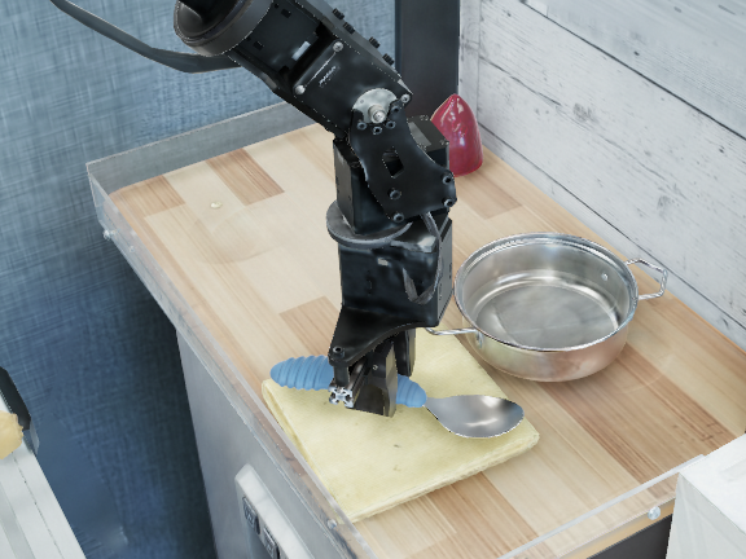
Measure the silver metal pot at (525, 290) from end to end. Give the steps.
True size ≈ 9.7 cm
Opposite edges: (466, 259), (625, 341)
Size in pixels = √((625 − 466)² + (341 − 259)²) = 179 px
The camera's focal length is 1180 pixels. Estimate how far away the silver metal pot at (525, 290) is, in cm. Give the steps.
Depth = focal length × true size ÷ size in pixels = 1180 × 9.7 ÷ 179 = 63.9 cm
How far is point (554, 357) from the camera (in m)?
0.598
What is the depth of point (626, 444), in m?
0.578
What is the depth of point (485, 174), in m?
0.769
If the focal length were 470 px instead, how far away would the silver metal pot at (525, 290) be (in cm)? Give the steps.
Depth = focal length × true size ÷ size in pixels = 470 × 9.7 ÷ 179 = 25.5 cm
